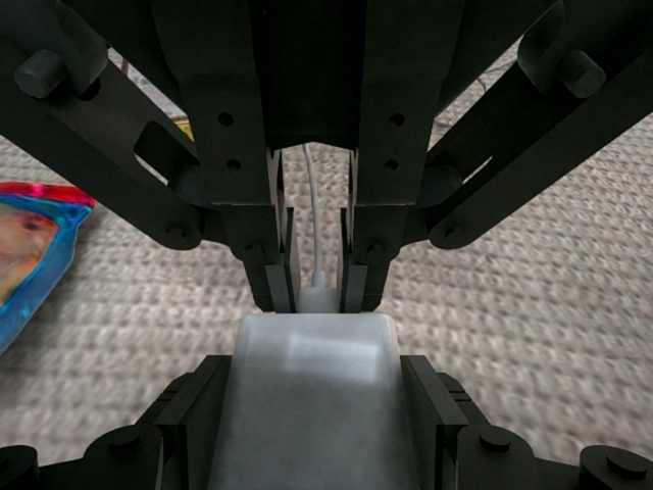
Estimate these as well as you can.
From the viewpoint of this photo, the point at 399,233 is 8.9 cm away.
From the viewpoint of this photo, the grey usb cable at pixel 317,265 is 14.2 cm away.
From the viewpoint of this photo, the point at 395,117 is 6.3 cm away.
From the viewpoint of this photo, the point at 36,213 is 17.1 cm away.
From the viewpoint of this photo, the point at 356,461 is 8.5 cm away.
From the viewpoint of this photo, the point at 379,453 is 8.6 cm away.
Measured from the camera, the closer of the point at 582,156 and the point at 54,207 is the point at 582,156.
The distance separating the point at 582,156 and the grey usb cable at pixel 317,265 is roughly 9.1 cm.
